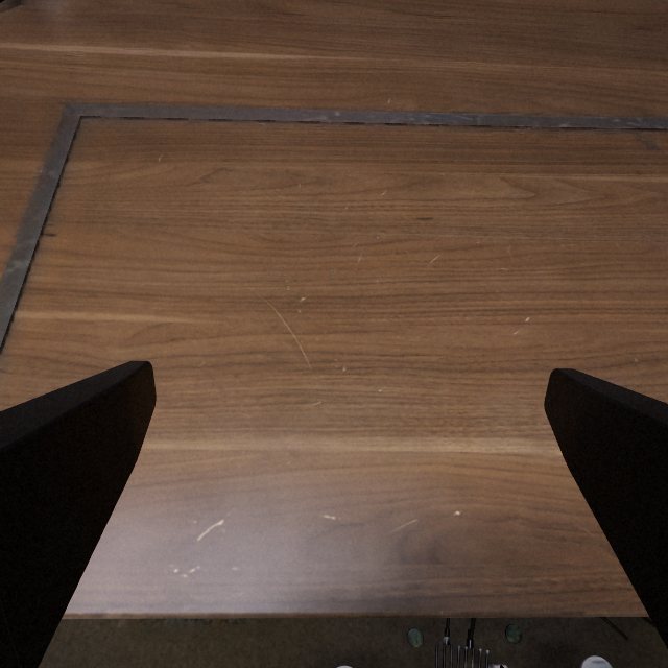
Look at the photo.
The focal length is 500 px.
gripper tip distance to the grey tape strip at (28, 243) - 43.9 cm
the point at (172, 252) left-right offset from the gripper axis - Left by 14.3 cm
the point at (264, 241) horizontal offset from tool tip - Left by 6.1 cm
the point at (479, 497) left-right relation to gripper - Right
the point at (172, 252) range from camera - 44.6 cm
in-hand camera vertical offset from the tool axis to the point at (479, 497) - Down by 19.7 cm
remaining gripper advance to the point at (264, 241) - 35.7 cm
